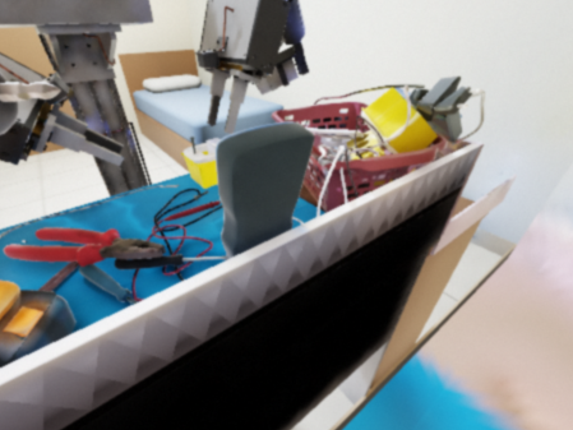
Estimate how far from the lens the red-handled pliers at 89,255 is. (Unit: inches) Answer in a sentence.
Answer:
It's 10.5 in away.
Estimate how far from the lens the spot at 498,98 is. (Unit: inches) Answer in a sentence.
Answer:
It's 56.4 in away.
Estimate how far from the lens the dark grey plug adapter at 433,106 is. (Unit: inches) Answer in a sentence.
Answer:
It's 14.4 in away.
Estimate how far from the lens the spot at 144,421 is. (Unit: inches) Answer in a sentence.
Answer:
It's 8.4 in away.
Estimate how far from the lens the spot at 257,347 is. (Unit: inches) Answer in a sentence.
Answer:
It's 11.0 in away.
